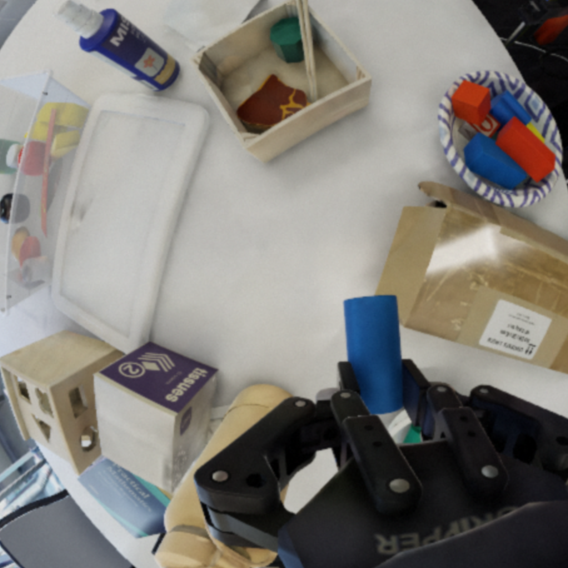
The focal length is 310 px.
Q1. Is the tissue box at column 167, row 400 less than 30 cm away from the gripper tips or not? True or false?
A1. true

Q2. How much does the wrist need to advance for the fingertips to be even with the brown cardboard box at column 519, row 310?
A2. roughly 9.3 cm

Q3. Up or down, going by the wrist camera, to point the end effector at the brown cardboard box at column 519, row 310?
A3. up

Q4. Estimate how far from the lens the wooden box at column 252, row 46 is.
A4. roughly 25.8 cm

Q5. Report the horizontal and vertical correction that brings the gripper in line with the wooden box at column 252, row 46.
A5. left: 10.2 cm, then up: 29.6 cm

Q6. How far do I need to slide sideways to line up with the brown cardboard box at column 519, row 310?
A6. right: 16.8 cm

